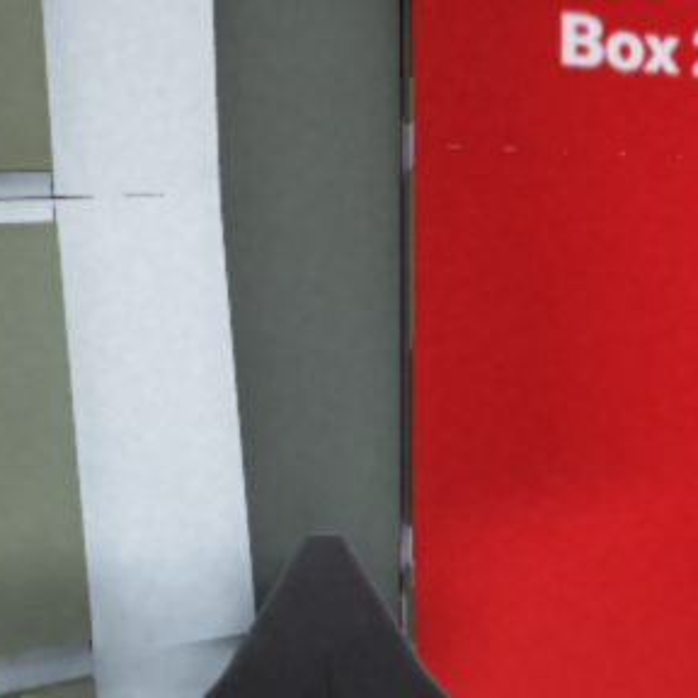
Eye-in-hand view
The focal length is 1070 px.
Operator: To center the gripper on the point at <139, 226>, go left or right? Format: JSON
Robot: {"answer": "left"}
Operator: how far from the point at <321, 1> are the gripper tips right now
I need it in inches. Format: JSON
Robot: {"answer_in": 2.5}
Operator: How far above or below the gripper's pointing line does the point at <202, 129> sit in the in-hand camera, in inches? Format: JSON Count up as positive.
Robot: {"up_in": 1.7}
